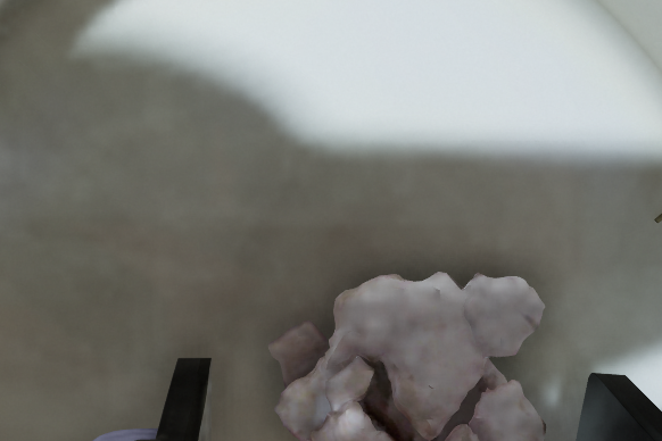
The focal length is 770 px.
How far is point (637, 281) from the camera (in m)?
0.169
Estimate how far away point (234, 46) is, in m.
0.149
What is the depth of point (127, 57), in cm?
15.0
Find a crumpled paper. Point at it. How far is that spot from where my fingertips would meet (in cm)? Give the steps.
Where the fingertips would meet: pixel (388, 385), depth: about 17.1 cm
Crumpled paper: pixel (436, 434), depth: about 15.2 cm
Forward = object depth - fingertip depth = 15.2 - 17.1 = -1.9 cm
Right of the fingertips: about 0.6 cm
Down from the fingertips: about 0.8 cm
Total distance = sqrt(forward^2 + right^2 + down^2) = sqrt((-1.9)^2 + 0.6^2 + 0.8^2) = 2.1 cm
